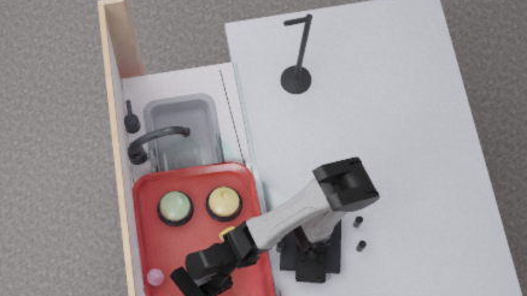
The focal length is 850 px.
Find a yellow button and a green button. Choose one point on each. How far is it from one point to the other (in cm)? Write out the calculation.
Yellow button: pixel (228, 199), depth ≈ 203.7 cm
Green button: pixel (177, 205), depth ≈ 204.0 cm
Offset in the image plane ≈ 12.2 cm
Depth offset = 204.0 - 203.7 = 0.3 cm
Total distance = sqrt(offset in the image plane^2 + depth offset^2) = sqrt(12.2^2 + 0.3^2) = 12.2 cm
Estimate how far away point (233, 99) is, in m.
2.165
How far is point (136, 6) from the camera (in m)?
3.103
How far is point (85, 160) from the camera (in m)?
2.933
